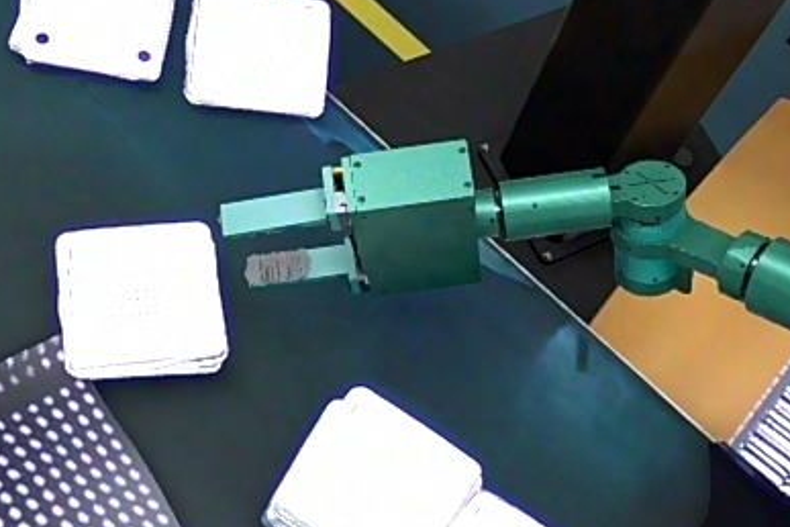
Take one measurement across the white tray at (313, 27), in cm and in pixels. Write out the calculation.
Physical size: about 12.0 cm
Edges: (186, 41), (326, 57)
Size in pixels = sqrt((326 - 186)^2 + (57 - 41)^2) = 141 px
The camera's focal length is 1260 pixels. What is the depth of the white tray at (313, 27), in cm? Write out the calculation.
Distance from the camera = focal length * physical size / size in pixels = 1260 * 12.0 / 141 = 107.2 cm
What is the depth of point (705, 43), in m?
1.173
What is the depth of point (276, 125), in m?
1.099
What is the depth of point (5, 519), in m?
0.932
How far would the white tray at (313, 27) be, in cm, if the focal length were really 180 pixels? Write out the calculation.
Distance from the camera = focal length * physical size / size in pixels = 180 * 12.0 / 141 = 15.3 cm
